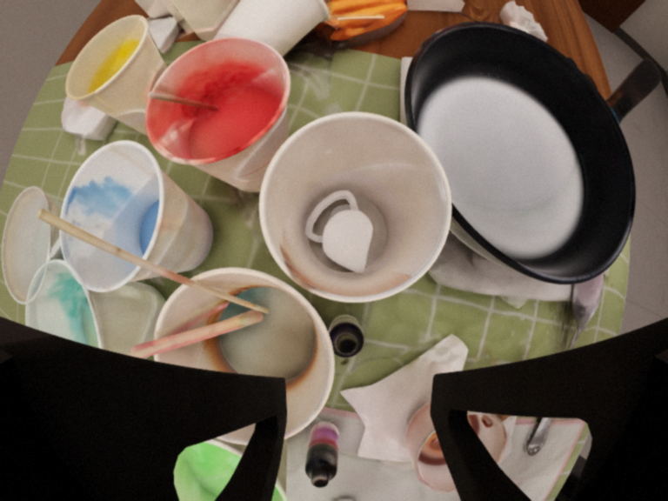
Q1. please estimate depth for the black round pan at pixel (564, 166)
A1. Roughly 17.6 centimeters.

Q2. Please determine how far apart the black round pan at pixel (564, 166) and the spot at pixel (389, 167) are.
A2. I get 16.0 centimeters.

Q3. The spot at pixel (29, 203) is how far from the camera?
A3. It's about 12.4 centimeters away.

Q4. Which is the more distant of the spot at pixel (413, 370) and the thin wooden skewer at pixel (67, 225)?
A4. The spot at pixel (413, 370) is further away.

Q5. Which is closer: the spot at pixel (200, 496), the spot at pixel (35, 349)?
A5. The spot at pixel (35, 349) is the nearer one.

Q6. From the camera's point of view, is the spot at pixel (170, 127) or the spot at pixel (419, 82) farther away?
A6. The spot at pixel (419, 82) is the more distant one.

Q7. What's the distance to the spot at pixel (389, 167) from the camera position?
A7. The spot at pixel (389, 167) sits about 14.7 centimeters away.

